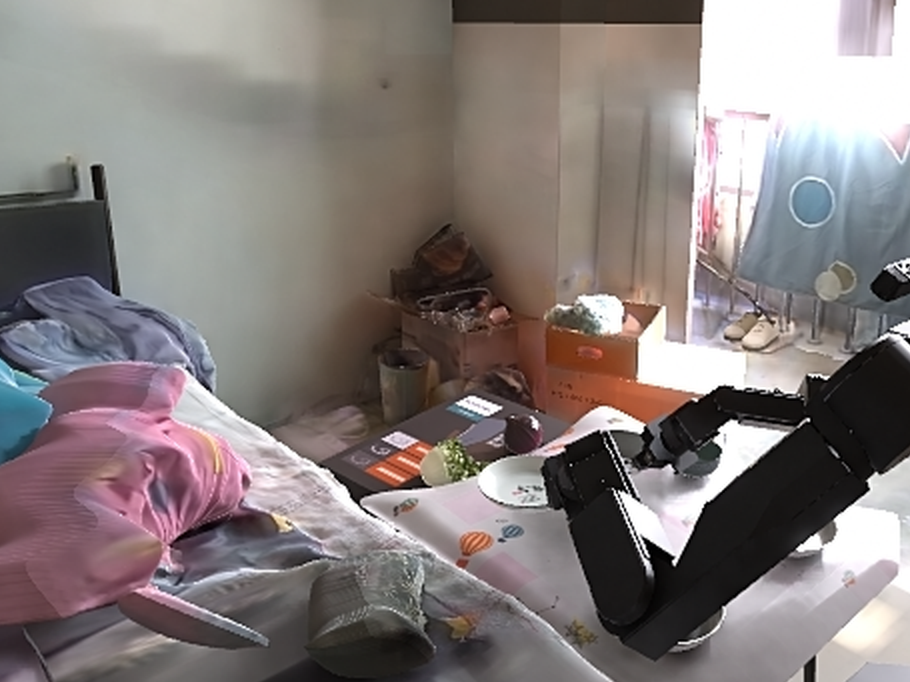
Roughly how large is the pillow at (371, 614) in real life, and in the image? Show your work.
Actual size: about 15.9 cm
Opposite edges: (306, 623), (419, 608)
Size in the image = sqrt((419 - 306)^2 + (623 - 608)^2) = 114 px
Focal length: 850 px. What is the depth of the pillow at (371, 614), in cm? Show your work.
Depth = focal length * actual size / size in the image = 850 * 15.9 / 114 = 118.6 cm
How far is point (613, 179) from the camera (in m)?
2.97
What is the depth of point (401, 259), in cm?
313.9
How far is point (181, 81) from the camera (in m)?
2.51
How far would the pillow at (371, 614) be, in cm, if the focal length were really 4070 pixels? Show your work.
Depth = focal length * actual size / size in the image = 4070 * 15.9 / 114 = 567.7 cm
